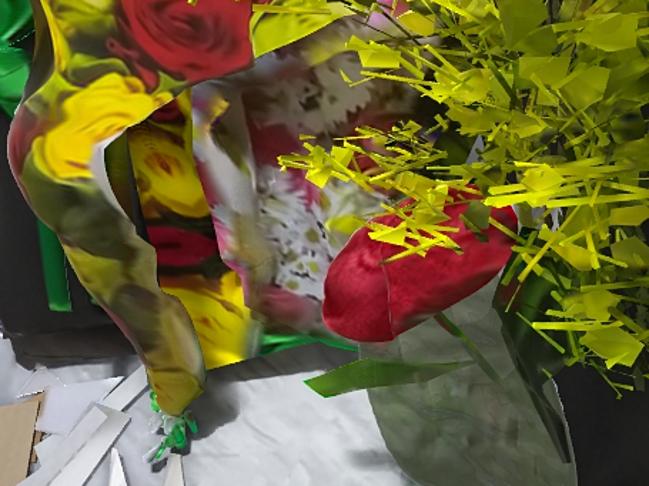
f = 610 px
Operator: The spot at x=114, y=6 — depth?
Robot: 22.8 cm.
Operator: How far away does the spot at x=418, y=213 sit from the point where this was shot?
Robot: 14.7 cm.
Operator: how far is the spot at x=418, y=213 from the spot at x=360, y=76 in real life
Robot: 10.0 cm.
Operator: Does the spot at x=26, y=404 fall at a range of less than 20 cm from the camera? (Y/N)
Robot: N.
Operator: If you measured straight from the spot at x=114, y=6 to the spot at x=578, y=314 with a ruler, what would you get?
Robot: 19.4 cm.
